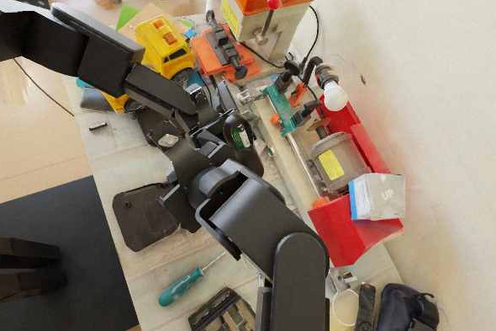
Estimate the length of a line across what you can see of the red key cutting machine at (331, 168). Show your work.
Physical span ≈ 44.9 cm
Endpoints: (281, 74), (374, 246)
Span in pixels = √((374 - 281)² + (246 - 74)²) = 196 px
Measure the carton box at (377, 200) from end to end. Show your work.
Physical span ≈ 9.6 cm
Endpoints: (377, 172), (377, 220)
Span in pixels = 220 - 172 = 48 px
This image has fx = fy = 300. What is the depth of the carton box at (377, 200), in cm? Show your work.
Depth = focal length × physical span / span in pixels = 300 × 9.6 / 48 = 60.0 cm
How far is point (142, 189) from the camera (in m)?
0.684
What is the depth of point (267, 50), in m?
0.865
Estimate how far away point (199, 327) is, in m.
0.644
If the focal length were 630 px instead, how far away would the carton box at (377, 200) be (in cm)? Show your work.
Depth = focal length × physical span / span in pixels = 630 × 9.6 / 48 = 126.0 cm
